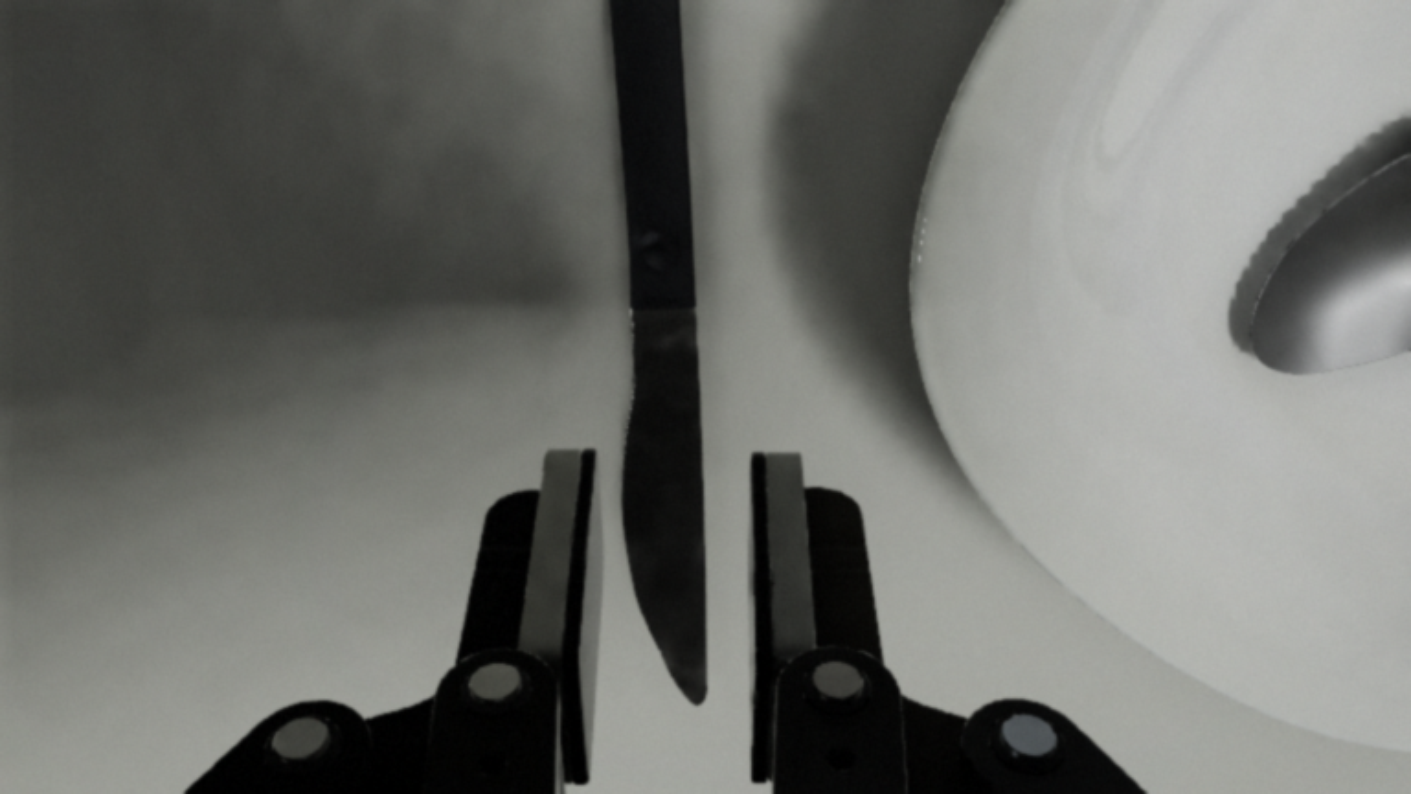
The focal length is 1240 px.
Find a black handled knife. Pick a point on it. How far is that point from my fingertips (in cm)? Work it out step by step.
Where the fingertips would meet: at (674, 505), depth: about 16.7 cm
Black handled knife: at (647, 85), depth: about 19.6 cm
Forward = object depth - fingertip depth = 19.6 - 16.7 = 2.9 cm
Right of the fingertips: about -0.5 cm
Down from the fingertips: about -6.4 cm
Total distance = sqrt(forward^2 + right^2 + down^2) = sqrt(2.9^2 + (-0.5)^2 + (-6.4)^2) = 7.0 cm
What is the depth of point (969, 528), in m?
0.257
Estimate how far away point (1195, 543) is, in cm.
21.9
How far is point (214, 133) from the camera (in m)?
0.205
